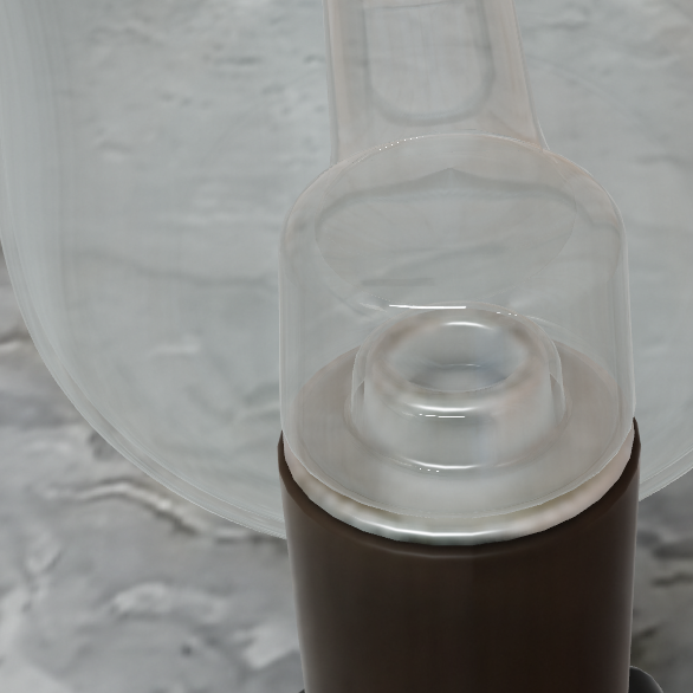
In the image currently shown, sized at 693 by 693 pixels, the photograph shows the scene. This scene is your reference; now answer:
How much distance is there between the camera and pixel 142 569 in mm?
161

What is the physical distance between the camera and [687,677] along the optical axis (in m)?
0.15

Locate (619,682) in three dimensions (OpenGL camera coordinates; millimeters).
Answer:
(15, -19, -71)

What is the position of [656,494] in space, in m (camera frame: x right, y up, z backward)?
(0.039, -0.019, -0.158)

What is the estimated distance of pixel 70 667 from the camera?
15.5 centimetres

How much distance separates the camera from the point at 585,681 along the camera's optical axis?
0.219 ft

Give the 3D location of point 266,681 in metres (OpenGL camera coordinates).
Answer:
(-0.009, -0.039, -0.152)

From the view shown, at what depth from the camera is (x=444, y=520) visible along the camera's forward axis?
0.196 feet

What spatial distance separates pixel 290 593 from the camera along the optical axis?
157 millimetres

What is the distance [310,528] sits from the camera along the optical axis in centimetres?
6.4

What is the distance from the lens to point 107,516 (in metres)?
0.17

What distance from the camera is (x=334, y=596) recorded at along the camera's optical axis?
65 millimetres
